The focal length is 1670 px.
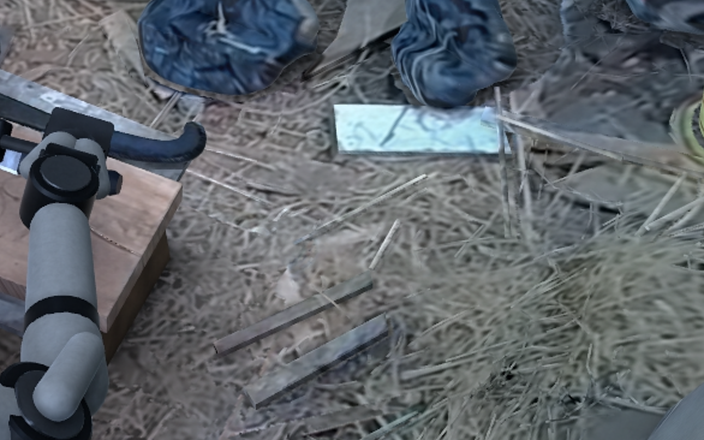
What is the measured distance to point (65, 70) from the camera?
2305 millimetres

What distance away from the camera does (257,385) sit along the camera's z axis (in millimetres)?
1948

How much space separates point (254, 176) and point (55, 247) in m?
0.730

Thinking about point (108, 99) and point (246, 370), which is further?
point (108, 99)

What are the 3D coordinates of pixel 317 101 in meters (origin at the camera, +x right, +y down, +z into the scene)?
(-0.046, -0.159, 2.256)

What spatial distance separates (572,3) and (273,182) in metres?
0.529

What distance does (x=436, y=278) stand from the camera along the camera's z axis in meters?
2.058

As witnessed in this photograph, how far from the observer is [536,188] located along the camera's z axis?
7.046ft

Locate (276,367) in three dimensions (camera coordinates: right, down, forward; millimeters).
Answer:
(-89, 174, 1979)

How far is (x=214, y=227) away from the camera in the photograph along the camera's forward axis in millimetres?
2118

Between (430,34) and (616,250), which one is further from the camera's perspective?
(430,34)

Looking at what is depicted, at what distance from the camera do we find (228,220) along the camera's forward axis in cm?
212.5

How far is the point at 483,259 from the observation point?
6.809ft

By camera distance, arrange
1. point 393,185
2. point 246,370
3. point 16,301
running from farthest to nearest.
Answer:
1. point 393,185
2. point 246,370
3. point 16,301

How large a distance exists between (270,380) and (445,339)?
21.5 centimetres

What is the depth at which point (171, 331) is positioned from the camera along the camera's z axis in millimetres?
2016

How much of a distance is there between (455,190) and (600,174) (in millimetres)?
188

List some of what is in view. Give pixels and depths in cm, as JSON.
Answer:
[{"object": "large black-handled knife", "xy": [161, 154], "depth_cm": 194.0}, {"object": "wooden batten", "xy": [306, 366], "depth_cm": 196.4}]
